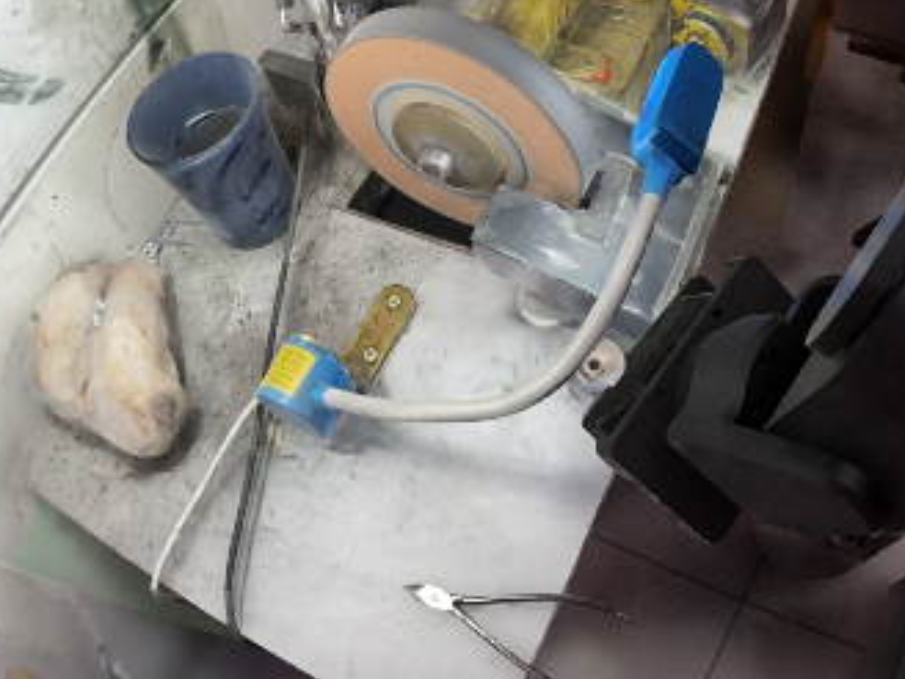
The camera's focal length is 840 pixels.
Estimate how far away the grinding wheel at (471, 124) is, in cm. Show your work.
Actual size: about 13.9 cm
Opposite edges: (345, 40), (581, 197)
Apparent size = sqrt((581 - 345)^2 + (197 - 40)^2) = 283 px
Distance from the camera = focal length * actual size / apparent size = 840 * 13.9 / 283 = 41.3 cm
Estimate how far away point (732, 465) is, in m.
0.265
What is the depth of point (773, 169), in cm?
141.1
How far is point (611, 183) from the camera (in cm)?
43.5
